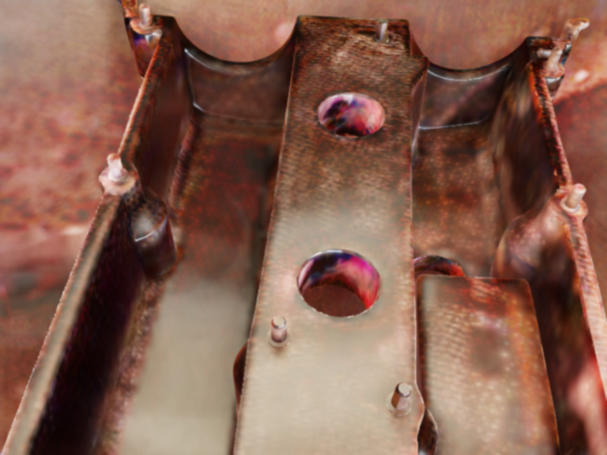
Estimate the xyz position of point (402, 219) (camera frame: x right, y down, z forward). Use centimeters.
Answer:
(3.7, -0.3, 24.8)

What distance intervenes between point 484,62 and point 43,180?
25.3cm

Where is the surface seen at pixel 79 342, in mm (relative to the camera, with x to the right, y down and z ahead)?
(-75, 39, 222)

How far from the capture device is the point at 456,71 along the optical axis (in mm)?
341

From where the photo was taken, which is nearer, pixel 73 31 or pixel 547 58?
pixel 547 58

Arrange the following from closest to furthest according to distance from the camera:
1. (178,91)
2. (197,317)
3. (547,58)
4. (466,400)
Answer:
(466,400), (197,317), (547,58), (178,91)

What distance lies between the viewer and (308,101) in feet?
0.953

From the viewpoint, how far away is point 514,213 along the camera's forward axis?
0.986 feet

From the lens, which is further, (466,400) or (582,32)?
(582,32)

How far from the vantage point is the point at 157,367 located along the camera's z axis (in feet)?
0.873

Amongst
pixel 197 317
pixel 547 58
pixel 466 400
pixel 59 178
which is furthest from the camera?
pixel 59 178

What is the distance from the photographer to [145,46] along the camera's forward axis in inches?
12.79

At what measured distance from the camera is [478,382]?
234 mm

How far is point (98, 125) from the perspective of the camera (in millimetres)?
366

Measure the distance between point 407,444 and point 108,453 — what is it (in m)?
0.113

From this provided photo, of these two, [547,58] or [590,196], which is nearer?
[547,58]

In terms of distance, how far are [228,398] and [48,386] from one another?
0.257 feet

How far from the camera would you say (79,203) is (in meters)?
0.361

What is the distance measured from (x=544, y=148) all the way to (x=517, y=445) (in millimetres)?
125

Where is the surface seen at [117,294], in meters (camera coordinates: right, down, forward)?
(-0.071, 0.026, 0.253)

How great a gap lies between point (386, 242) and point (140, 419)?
115 millimetres

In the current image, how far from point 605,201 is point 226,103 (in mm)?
210

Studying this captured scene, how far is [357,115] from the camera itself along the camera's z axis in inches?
11.93
